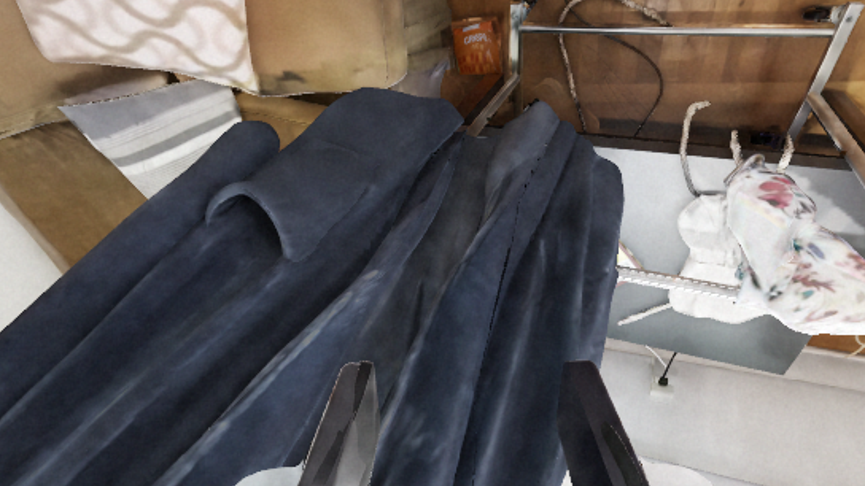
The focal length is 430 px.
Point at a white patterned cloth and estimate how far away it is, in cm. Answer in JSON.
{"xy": [787, 273], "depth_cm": 50.0}
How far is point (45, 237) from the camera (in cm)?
109.3
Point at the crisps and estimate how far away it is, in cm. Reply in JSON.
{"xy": [477, 53], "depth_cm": 125.0}
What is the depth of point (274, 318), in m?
0.421
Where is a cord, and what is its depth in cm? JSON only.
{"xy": [686, 173], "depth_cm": 84.3}
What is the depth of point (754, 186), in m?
0.617
